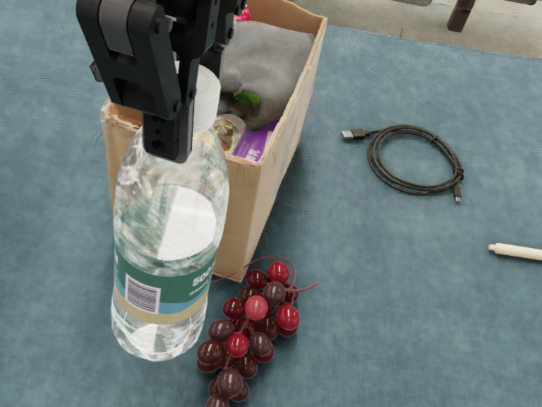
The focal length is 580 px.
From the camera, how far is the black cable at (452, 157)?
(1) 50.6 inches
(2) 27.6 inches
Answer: (2)
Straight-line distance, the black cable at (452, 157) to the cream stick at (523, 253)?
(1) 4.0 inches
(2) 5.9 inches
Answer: (2)
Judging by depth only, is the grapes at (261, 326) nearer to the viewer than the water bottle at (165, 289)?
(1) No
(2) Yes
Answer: (1)
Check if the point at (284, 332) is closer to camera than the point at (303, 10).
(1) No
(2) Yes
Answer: (2)
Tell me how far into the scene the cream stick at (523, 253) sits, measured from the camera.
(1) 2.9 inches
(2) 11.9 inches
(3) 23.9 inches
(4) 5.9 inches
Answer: (3)
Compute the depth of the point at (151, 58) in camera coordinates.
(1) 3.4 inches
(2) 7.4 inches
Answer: (2)
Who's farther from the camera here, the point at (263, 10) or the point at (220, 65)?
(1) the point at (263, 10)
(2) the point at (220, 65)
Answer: (1)
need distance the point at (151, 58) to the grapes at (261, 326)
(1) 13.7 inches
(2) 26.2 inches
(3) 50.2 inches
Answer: (1)
